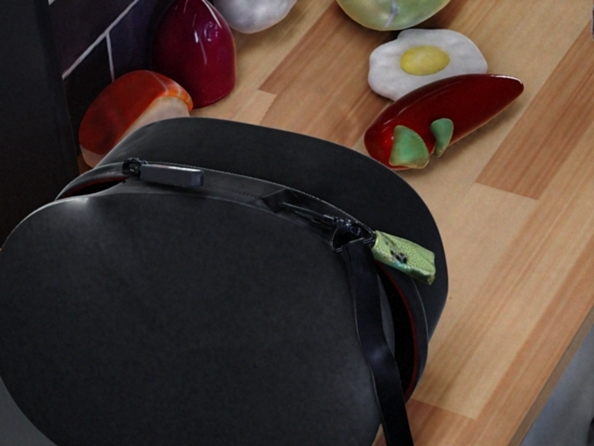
Q: Please tell me whether the surface at [501, 15] or the surface at [94, 261] is farther from the camera.
A: surface at [501, 15]
Q: Estimate the camera's range to the surface at [517, 13]. Report lengths in centimeters.
A: 110.0
Q: Is the surface at [585, 343] farther from the camera than the surface at [168, 187], or is it the other way around?
A: surface at [585, 343]
Q: How do the surface at [47, 219] and the surface at [452, 180] compare, which is closer to the camera?
A: surface at [47, 219]
Q: In three-dimensional space, how far apart are the surface at [501, 15] and the surface at [94, 261], in centimeters?
A: 32.8
